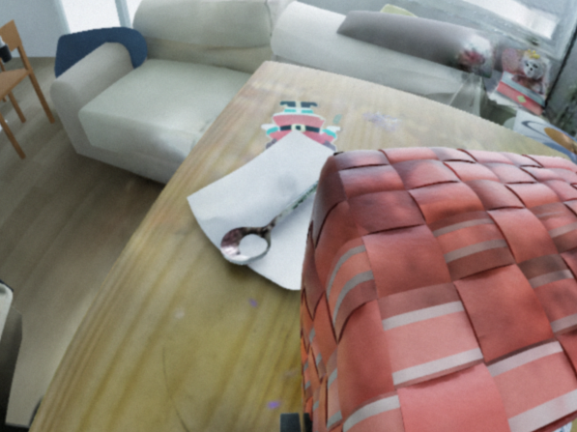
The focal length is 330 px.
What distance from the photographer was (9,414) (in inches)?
31.44

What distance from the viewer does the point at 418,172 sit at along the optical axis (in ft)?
0.27

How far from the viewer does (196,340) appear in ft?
0.70

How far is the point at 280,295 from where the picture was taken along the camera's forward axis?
23.9 centimetres

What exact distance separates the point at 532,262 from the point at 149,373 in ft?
0.74

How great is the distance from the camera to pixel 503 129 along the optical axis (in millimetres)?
396

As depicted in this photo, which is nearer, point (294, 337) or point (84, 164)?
point (294, 337)

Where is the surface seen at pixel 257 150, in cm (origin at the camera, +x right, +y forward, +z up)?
(-3.2, 33.1, 6.7)

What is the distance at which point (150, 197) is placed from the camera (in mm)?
1473

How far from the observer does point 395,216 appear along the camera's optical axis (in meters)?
0.07

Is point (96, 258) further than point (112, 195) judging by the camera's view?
No

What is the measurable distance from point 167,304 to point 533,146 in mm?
505

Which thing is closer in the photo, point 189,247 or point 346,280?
point 346,280

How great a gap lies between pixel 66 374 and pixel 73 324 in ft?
3.85

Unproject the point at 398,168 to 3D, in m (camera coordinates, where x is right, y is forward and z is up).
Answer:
(0.030, 0.085, 0.013)

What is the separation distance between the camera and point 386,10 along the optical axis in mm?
1369

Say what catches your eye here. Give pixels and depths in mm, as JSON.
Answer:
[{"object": "pillow", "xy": [482, 45], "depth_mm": 1100}, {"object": "plush toy", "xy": [532, 69], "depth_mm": 1174}, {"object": "metal spoon", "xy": [233, 239], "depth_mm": 256}, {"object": "red woven basket", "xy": [498, 331], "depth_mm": 46}]

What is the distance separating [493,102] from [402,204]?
1570mm
